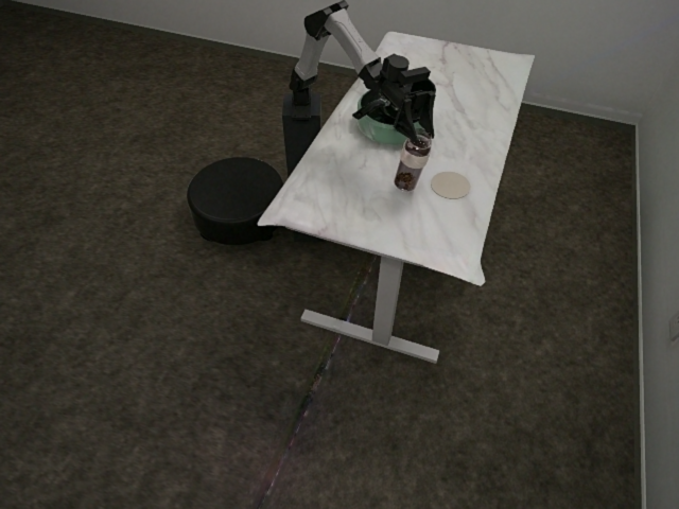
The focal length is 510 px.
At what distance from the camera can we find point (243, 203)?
7.504 ft

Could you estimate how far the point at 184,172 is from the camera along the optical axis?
2.729 meters

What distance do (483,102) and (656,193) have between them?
1044 millimetres

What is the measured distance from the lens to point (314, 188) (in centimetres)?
162.6

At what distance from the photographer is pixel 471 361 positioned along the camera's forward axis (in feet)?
6.694

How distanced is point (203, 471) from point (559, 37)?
2707 millimetres

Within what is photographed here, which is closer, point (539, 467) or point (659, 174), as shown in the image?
point (539, 467)

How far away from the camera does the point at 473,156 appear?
1.728m

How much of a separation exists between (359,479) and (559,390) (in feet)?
2.778

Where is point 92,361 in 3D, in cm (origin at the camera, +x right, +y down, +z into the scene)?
(-98.3, 42.5, 202.9)

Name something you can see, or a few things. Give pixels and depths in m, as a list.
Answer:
- cream round coaster (456,189): 1.622 m
- clear bottle (417,160): 1.477 m

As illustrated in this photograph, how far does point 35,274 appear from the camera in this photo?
2.298 m

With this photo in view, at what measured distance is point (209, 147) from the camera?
285.8cm

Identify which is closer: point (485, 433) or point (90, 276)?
point (485, 433)

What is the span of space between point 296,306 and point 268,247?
0.363 meters

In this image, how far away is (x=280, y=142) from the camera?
2.891 m

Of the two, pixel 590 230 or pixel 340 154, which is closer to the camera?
pixel 340 154

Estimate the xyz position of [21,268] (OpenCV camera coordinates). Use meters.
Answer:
(-1.445, 0.065, 2.316)
